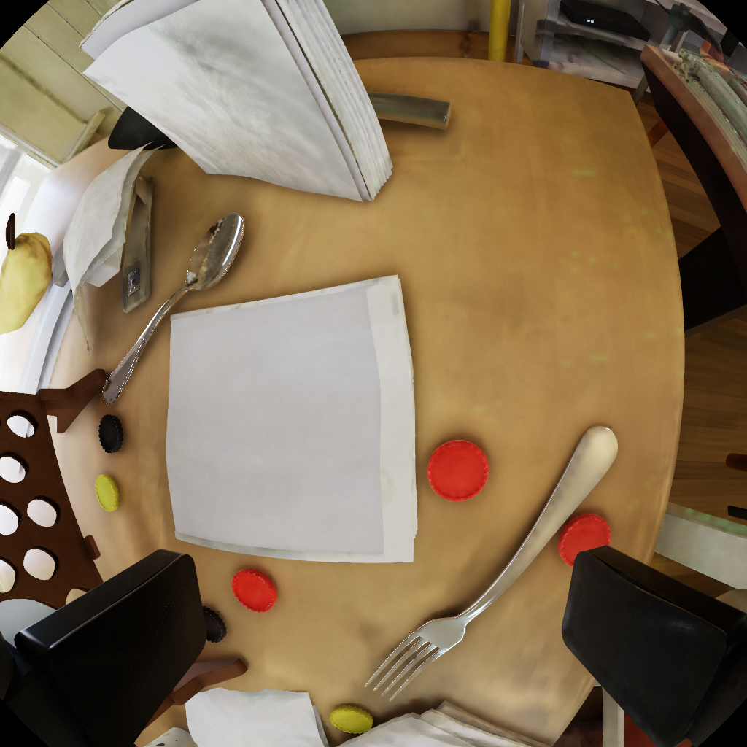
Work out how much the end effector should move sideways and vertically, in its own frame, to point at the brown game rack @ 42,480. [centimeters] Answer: left 24 cm, then down 2 cm
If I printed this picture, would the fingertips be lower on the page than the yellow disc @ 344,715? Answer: no
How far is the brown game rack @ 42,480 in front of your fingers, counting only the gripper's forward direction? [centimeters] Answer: approx. 10 cm
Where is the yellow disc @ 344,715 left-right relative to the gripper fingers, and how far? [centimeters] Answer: left 2 cm
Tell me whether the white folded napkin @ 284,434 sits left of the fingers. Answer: yes
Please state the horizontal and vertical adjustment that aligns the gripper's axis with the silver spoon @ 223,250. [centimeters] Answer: left 11 cm, then up 15 cm
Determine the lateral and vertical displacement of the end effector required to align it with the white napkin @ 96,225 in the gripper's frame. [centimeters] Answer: left 20 cm, then up 16 cm
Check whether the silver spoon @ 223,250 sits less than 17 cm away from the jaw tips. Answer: no
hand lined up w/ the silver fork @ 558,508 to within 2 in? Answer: no
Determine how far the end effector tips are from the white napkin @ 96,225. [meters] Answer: approx. 0.28 m
